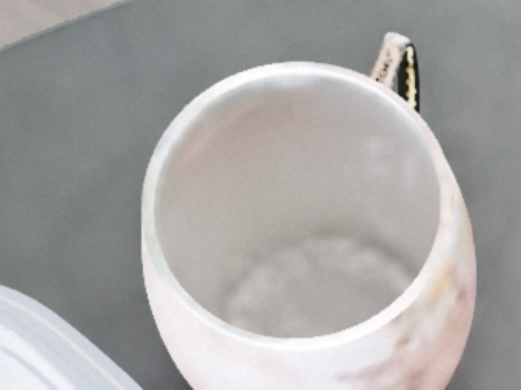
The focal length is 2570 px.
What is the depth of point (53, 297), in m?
0.787
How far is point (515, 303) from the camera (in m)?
0.778
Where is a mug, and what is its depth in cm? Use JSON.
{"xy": [358, 261], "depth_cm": 78.4}
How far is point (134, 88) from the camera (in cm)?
82.4
